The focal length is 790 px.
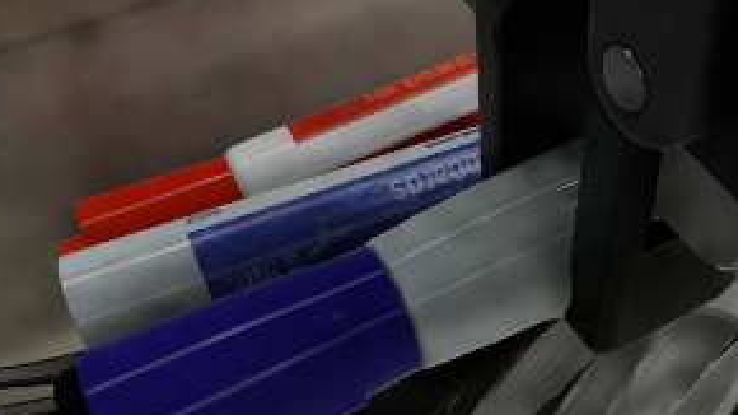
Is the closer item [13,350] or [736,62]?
[736,62]

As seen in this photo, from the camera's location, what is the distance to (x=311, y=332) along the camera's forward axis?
80 millimetres

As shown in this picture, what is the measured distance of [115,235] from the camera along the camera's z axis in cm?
12.9

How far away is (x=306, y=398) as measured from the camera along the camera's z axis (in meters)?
0.080

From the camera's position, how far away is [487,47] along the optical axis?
83 mm

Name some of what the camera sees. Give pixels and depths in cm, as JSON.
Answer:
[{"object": "white marker", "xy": [484, 286], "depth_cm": 8.2}]

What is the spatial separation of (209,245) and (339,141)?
0.097 feet

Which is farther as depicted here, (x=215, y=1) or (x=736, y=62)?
(x=215, y=1)

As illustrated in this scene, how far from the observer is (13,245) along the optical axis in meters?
0.152

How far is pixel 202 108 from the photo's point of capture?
15.4 centimetres

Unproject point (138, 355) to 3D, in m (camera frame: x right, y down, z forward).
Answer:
(-0.021, 0.014, 0.080)

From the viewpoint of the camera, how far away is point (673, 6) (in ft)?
0.152

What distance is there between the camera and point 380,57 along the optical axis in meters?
0.161

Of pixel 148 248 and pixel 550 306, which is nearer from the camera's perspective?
pixel 550 306

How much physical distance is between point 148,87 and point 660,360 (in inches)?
3.95

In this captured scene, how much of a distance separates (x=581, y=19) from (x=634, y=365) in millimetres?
67

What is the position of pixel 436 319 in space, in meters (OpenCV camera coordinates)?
(0.007, 0.012, 0.082)
